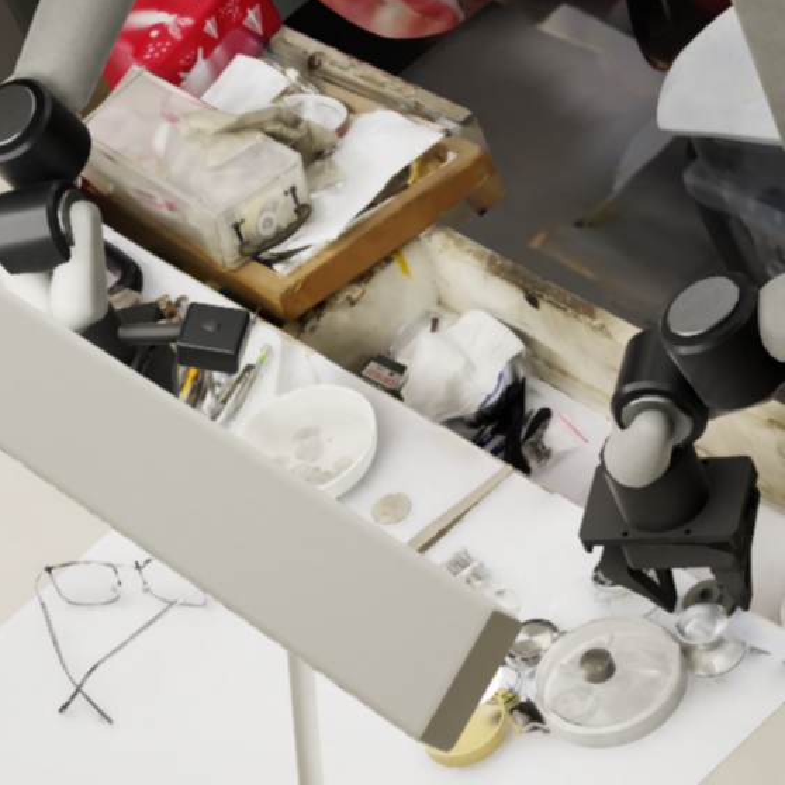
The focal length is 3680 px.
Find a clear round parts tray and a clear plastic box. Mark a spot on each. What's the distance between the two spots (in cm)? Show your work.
Clear round parts tray: at (636, 681), depth ≈ 228.4 cm
Clear plastic box: at (220, 190), depth ≈ 281.2 cm
Offset in the image plane ≈ 39.2 cm
Depth offset = 281.2 - 228.4 = 52.8 cm
Distance = √(offset in the image plane² + depth offset²) = √(39.2² + 52.8²) = 65.8 cm
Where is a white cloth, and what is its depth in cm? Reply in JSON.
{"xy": [464, 384], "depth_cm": 277.9}
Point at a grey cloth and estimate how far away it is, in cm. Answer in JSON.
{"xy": [249, 124], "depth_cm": 285.4}
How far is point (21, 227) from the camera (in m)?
2.386
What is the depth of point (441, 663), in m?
1.765
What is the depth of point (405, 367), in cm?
283.5
